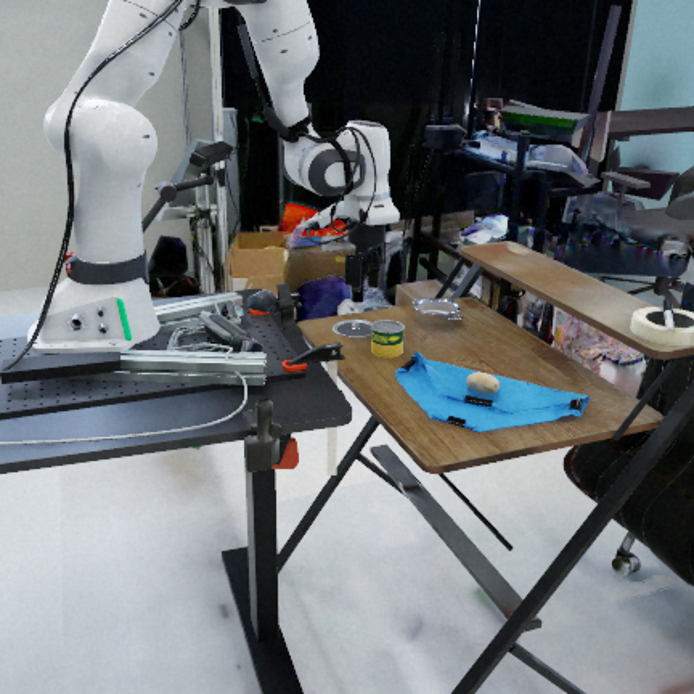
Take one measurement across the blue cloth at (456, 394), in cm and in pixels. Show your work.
Actual size ~ 28.7 cm
Endpoints: (396, 379), (555, 420)
Size in the image = sqrt((555 - 396)**2 + (420 - 379)**2) = 164 px
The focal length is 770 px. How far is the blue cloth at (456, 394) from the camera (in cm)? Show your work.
Distance from the camera = focal length * actual size / size in the image = 770 * 28.7 / 164 = 134.8 cm
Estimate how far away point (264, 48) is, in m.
1.295
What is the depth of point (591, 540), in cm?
129.1
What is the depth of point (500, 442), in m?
1.225
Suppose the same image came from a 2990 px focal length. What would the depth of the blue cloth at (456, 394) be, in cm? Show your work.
Distance from the camera = focal length * actual size / size in the image = 2990 * 28.7 / 164 = 523.2 cm
